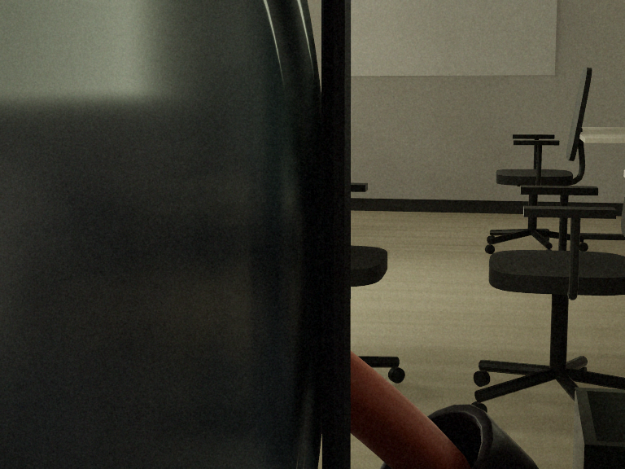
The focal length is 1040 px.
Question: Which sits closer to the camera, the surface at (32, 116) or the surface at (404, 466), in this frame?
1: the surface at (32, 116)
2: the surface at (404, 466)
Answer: 1

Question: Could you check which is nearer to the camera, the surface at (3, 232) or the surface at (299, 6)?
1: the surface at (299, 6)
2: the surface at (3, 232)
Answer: 2

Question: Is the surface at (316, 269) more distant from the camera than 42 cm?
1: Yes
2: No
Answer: 2

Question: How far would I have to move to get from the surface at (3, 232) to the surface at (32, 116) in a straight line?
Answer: 1 cm

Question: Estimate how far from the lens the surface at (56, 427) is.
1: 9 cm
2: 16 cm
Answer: 1

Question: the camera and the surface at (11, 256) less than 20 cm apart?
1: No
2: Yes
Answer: 2

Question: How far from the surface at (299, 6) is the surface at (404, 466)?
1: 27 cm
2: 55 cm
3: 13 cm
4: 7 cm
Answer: 3

